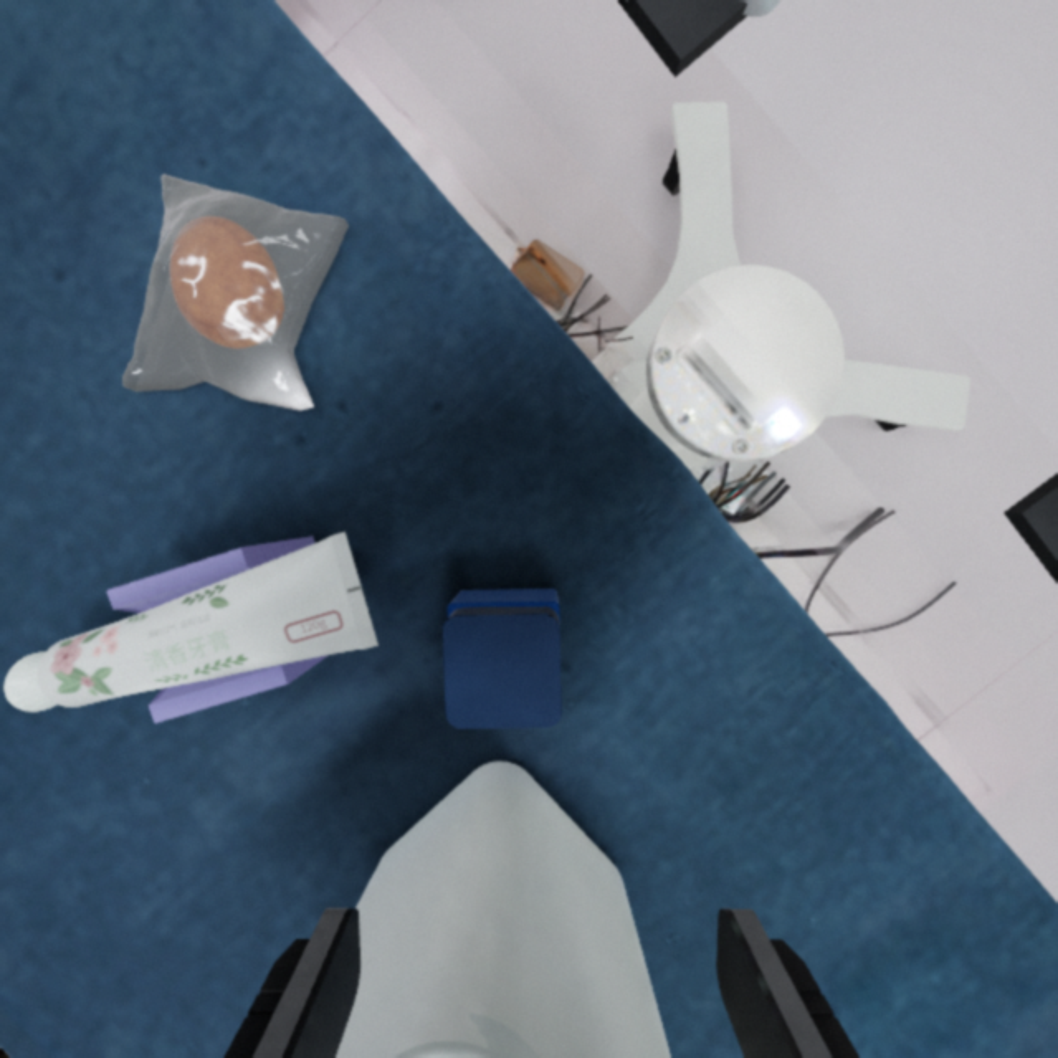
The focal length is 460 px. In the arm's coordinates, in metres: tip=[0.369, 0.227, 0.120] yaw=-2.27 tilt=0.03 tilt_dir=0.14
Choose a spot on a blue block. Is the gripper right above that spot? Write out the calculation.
Blue block: pixel (500, 667)
Where the gripper would land: (539, 701)
Error right in the image: about -0.021 m
Error up in the image: about 0.019 m
Image right, in the arm's axes = (cos(yaw), sin(yaw)) = (cos(-2.27), sin(-2.27)) = (-0.644, -0.765)
Image up, in the arm's axes = (-sin(yaw), cos(yaw)) = (0.765, -0.644)
Move = error right * image right + error up * image up = -0.021 * (-0.644, -0.765) + 0.019 * (0.765, -0.644) = (0.028, 0.004) m
New position = tip + move = (0.369, 0.227) + (0.028, 0.004) = (0.397, 0.231) m
Distance to move = sqrt(0.028^2 + 0.004^2) = 0.028 m
Lined up (within 0.02 m)? 0.028 >= 0.02, so no
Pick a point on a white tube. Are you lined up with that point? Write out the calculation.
White tube: pixel (305, 604)
Where the gripper would land: (539, 701)
Error right in the image: about -0.112 m
Error up in the image: about 0.055 m
Image right, in the arm's axes = (cos(yaw), sin(yaw)) = (cos(-2.27), sin(-2.27)) = (-0.644, -0.765)
Image up, in the arm's axes = (-sin(yaw), cos(yaw)) = (0.765, -0.644)
Move = error right * image right + error up * image up = -0.112 * (-0.644, -0.765) + 0.055 * (0.765, -0.644) = (0.114, 0.050) m
New position = tip + move = (0.369, 0.227) + (0.114, 0.050) = (0.483, 0.277) m
Distance to move = sqrt(0.114^2 + 0.050^2) = 0.124 m
Lined up (within 0.02 m)? 0.124 >= 0.02, so no
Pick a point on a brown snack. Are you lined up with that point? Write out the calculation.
Brown snack: pixel (233, 260)
Where the gripper would land: (539, 701)
Error right in the image: about -0.169 m
Error up in the image: about 0.237 m
Image right, in the arm's axes = (cos(yaw), sin(yaw)) = (cos(-2.27), sin(-2.27)) = (-0.644, -0.765)
Image up, in the arm's axes = (-sin(yaw), cos(yaw)) = (0.765, -0.644)
Move = error right * image right + error up * image up = -0.169 * (-0.644, -0.765) + 0.237 * (0.765, -0.644) = (0.290, -0.023) m
New position = tip + move = (0.369, 0.227) + (0.290, -0.023) = (0.659, 0.204) m
Distance to move = sqrt(0.290^2 + (-0.023)^2) = 0.291 m
Lined up (within 0.02 m)? 0.291 >= 0.02, so no
